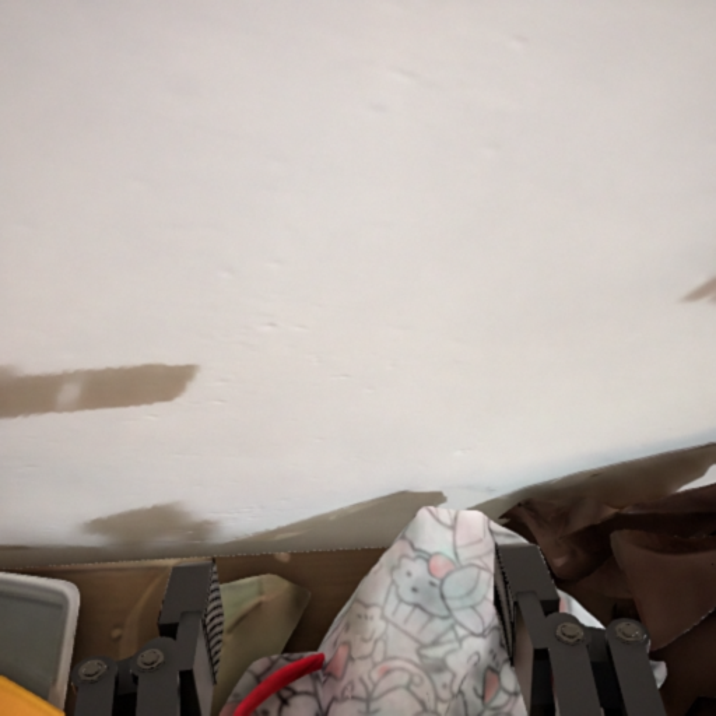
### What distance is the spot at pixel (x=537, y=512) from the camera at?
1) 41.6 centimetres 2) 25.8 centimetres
1

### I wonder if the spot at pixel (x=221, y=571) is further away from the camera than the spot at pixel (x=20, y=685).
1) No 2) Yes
2

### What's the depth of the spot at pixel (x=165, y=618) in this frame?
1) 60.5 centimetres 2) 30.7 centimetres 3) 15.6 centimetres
3

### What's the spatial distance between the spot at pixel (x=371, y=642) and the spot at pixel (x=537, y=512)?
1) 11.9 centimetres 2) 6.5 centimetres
1

